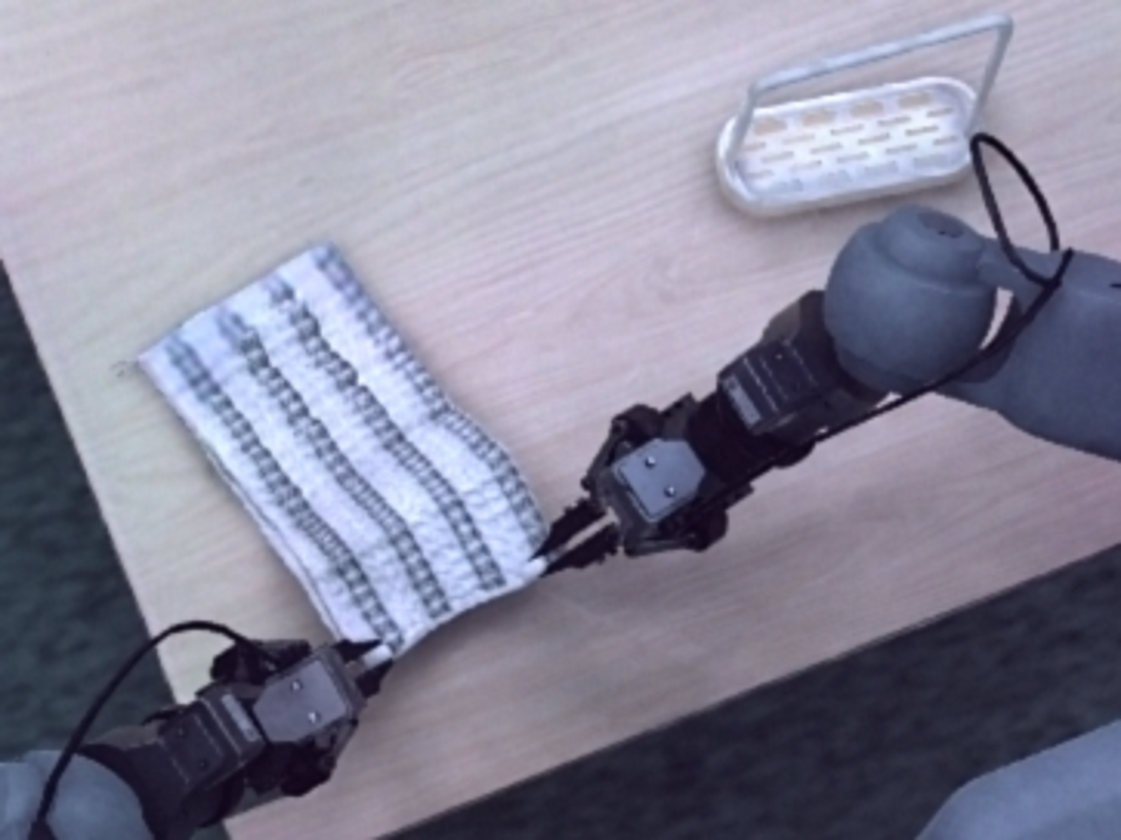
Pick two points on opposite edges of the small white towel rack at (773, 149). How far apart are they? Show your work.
Physical span ≈ 17.4 cm
Edges: (716, 167), (991, 93)
Apparent span = √((991 - 716)² + (167 - 93)²) = 285 px
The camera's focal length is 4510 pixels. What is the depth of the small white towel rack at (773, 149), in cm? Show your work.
Depth = focal length × physical span / apparent span = 4510 × 17.4 / 285 = 275.3 cm
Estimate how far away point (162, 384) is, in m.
2.707
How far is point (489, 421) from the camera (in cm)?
272.9
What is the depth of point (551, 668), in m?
2.693
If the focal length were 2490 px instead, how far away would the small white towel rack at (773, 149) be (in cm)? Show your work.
Depth = focal length × physical span / apparent span = 2490 × 17.4 / 285 = 152.0 cm
